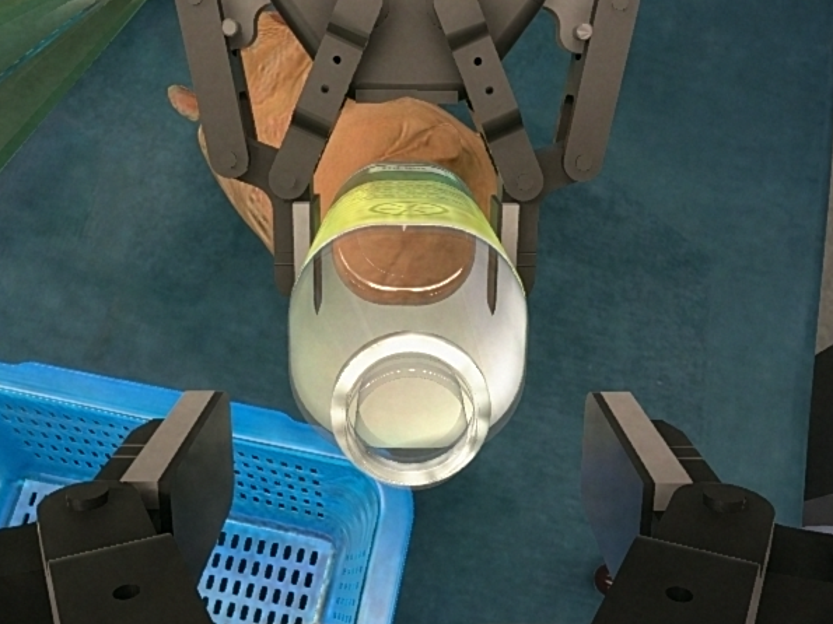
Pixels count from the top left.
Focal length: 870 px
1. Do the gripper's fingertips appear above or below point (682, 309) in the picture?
Below
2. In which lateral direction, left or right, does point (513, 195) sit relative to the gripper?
Right
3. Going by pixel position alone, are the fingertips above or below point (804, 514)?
Above
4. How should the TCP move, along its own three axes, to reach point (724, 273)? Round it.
20 cm to the right / 6 cm down / 40 cm forward
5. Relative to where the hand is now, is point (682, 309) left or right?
Right
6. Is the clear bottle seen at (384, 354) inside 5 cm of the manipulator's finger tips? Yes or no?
Yes
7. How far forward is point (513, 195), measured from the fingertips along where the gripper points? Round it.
13 cm
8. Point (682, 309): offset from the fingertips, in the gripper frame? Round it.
17 cm to the right / 8 cm down / 38 cm forward
